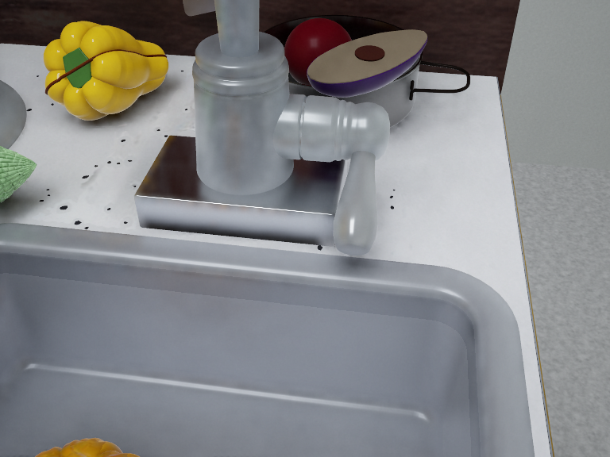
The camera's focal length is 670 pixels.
[request] If I'm looking through this camera, how far away is the spot at pixel (26, 362)? A rough figure will do.
[reply] 12 inches.
[request] I want to know how far the tap lever at (363, 232) is from the camera. A rough figure will do.
[reply] 10 inches.
[request] The tap lever at (363, 232) is how far from the yellow bell pepper at (86, 63)? A rough figure will do.
[reply] 7 inches.
[request] Does the spot at pixel (494, 35) lie farther from the camera than the yellow bell pepper at (86, 63)?
[reply] Yes.
[request] Please tell me whether the spot at pixel (331, 424) or the spot at pixel (586, 173) is farther from the camera.
[reply] The spot at pixel (586, 173).
[request] I want the one farther from the camera, the spot at pixel (215, 438) or the spot at pixel (597, 25).
[reply] The spot at pixel (597, 25).
[request] Please estimate how far the spot at pixel (597, 25) lies from the spot at pixel (215, 438). A rough figure will do.
[reply] 39 inches.
[request] I'd like the distance from the camera to the spot at pixel (9, 122). A rough figure will do.
[reply] 13 inches.
